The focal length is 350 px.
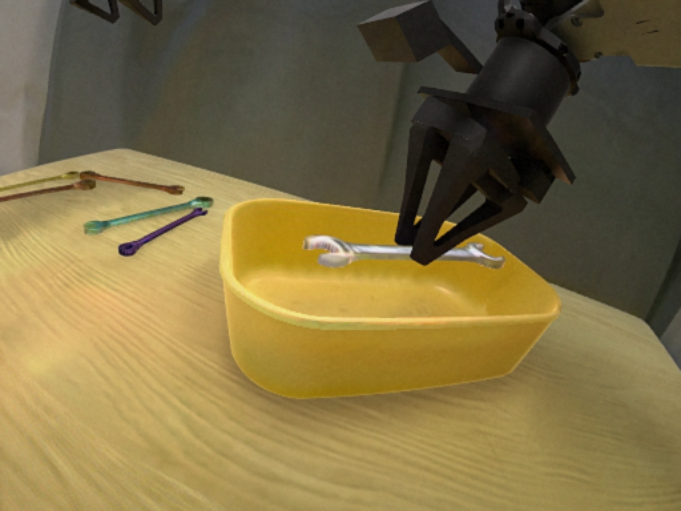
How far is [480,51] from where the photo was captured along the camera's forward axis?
368 mm

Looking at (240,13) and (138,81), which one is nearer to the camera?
(240,13)

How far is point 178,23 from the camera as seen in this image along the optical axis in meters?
0.469

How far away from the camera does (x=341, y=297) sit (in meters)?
0.298

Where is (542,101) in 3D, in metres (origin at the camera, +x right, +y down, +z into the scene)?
(0.117, -0.089, 0.168)

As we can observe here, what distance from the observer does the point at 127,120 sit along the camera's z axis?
0.585m

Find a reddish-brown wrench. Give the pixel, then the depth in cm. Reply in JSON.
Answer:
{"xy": [172, 189], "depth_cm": 43.6}

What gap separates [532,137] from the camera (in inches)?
6.27

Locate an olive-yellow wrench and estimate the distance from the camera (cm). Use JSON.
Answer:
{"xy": [72, 173], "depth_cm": 42.0}

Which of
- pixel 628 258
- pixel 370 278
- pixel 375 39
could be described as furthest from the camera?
pixel 628 258

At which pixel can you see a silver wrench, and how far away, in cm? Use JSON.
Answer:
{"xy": [349, 252], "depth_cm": 19.6}

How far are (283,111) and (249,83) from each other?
0.071 metres

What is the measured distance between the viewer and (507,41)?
17.2 centimetres

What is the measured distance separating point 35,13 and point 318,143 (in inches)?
20.90

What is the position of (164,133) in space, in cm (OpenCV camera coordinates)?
(-33.7, -23.3, 58.7)

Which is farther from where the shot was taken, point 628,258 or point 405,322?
point 628,258

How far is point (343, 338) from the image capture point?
0.161 metres

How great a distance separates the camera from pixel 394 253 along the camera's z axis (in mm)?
211

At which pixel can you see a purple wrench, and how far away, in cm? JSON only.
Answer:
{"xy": [133, 246], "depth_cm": 28.4}

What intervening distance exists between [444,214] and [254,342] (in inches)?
4.94

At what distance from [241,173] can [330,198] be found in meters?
0.167

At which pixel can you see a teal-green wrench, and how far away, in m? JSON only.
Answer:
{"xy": [96, 225], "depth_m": 0.302}
